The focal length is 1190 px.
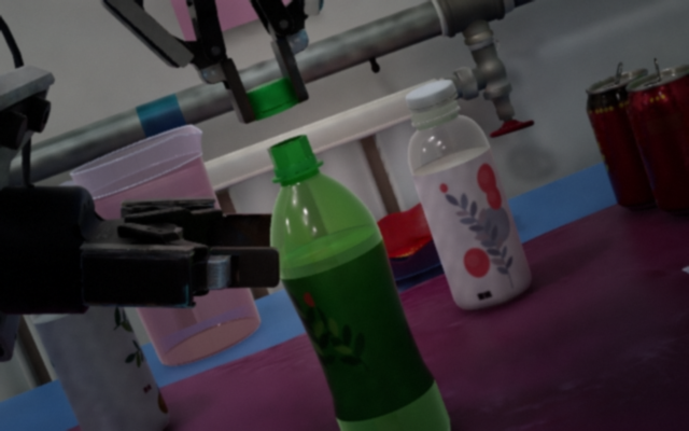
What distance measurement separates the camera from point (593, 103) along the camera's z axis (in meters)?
1.03

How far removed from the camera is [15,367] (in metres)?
1.27

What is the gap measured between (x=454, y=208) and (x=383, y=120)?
376mm

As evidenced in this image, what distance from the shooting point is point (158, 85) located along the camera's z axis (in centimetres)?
131.0

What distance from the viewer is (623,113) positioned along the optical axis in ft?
3.31

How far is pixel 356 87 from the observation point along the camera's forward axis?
133.4 cm

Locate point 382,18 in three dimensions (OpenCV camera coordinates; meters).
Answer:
(0.041, -0.209, 1.265)

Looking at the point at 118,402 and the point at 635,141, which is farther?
the point at 635,141

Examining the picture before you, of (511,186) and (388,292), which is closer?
(388,292)

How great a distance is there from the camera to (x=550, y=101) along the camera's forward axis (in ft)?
4.46

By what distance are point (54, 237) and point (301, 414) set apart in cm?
27.3

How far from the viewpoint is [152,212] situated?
28.00 inches

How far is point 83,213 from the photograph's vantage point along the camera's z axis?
67.9 cm

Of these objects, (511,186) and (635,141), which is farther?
(511,186)

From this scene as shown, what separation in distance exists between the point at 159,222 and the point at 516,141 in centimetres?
72.8

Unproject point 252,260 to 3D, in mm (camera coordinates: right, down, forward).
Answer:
(-50, 24, 646)

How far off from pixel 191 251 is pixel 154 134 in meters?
0.64
